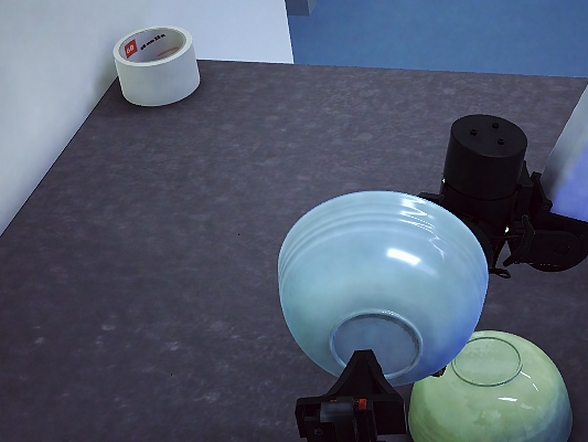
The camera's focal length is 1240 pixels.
### What's the depth of point <86, 220> in this frame?
1: 1118 cm 2: 145 cm 3: 286 cm 4: 565 cm
2: 145 cm

### How far does the camera sit from point <438, 133>?
1: 532 cm 2: 150 cm 3: 282 cm 4: 79 cm
2: 150 cm

### Guess how far the blue bowl at pixel <357, 256> is from the lens.
1: 155 cm 2: 80 cm 3: 299 cm 4: 41 cm
2: 80 cm

